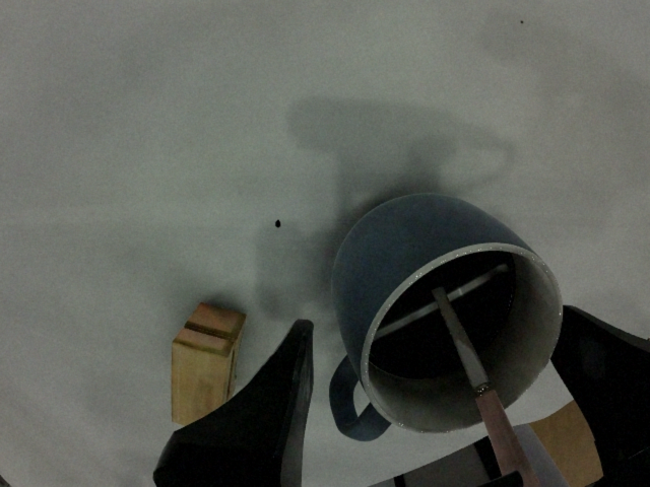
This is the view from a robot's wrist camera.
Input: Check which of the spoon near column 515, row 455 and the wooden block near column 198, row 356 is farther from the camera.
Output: the wooden block
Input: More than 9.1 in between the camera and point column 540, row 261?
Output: no
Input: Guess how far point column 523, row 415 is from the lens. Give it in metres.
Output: 0.23 m
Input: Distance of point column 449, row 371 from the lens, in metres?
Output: 0.15 m
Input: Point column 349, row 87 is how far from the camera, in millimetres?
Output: 160 mm
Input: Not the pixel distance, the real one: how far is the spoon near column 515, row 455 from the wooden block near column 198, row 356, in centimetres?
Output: 14 cm
